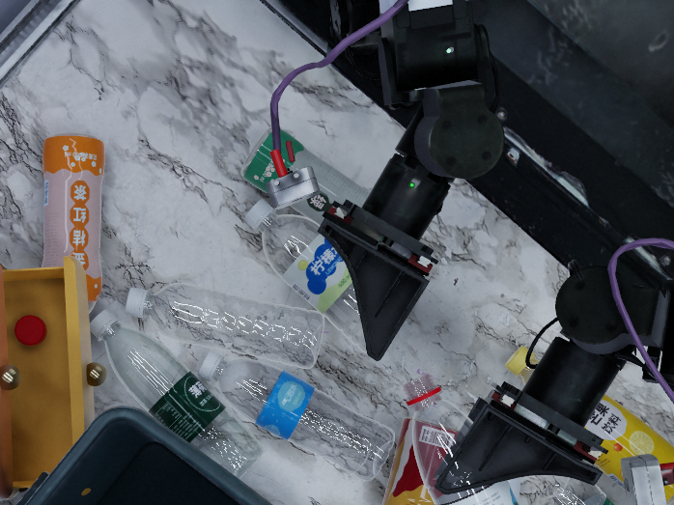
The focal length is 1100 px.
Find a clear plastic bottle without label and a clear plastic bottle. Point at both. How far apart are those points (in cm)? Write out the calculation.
Clear plastic bottle without label: at (241, 326), depth ≈ 114.5 cm
Clear plastic bottle: at (438, 425), depth ≈ 89.0 cm
Offset in the image plane ≈ 18.0 cm
Depth offset = 114.5 - 89.0 = 25.5 cm
Straight-line distance = √(offset in the image plane² + depth offset²) = √(18.0² + 25.5²) = 31.2 cm
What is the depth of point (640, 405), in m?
1.208
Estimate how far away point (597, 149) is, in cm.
122.0
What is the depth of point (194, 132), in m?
1.216
